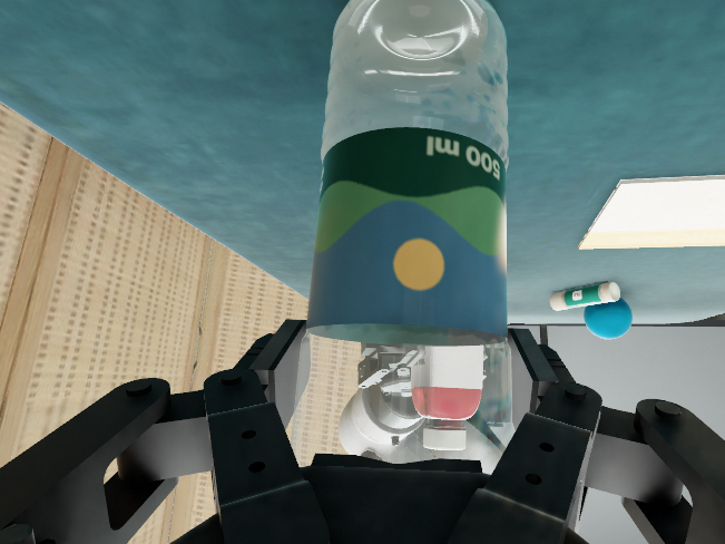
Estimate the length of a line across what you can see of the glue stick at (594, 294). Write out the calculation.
True size ~ 7.2 cm
Opposite edges: (564, 299), (620, 290)
Size in the image = sqrt((620 - 564)**2 + (299 - 290)**2) = 57 px
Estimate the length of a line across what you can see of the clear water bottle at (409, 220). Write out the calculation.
True size ~ 5.8 cm
Opposite edges: (317, 217), (506, 225)
Size in the image = sqrt((506 - 317)**2 + (225 - 217)**2) = 189 px
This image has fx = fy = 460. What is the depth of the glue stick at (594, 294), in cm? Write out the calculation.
Distance = focal length * true size / size in the image = 460 * 7.2 / 57 = 58.1 cm
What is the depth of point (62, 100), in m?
0.23
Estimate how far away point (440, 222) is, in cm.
12.7
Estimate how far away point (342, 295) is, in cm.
12.6
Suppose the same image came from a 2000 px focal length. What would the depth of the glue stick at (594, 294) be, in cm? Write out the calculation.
Distance = focal length * true size / size in the image = 2000 * 7.2 / 57 = 252.6 cm
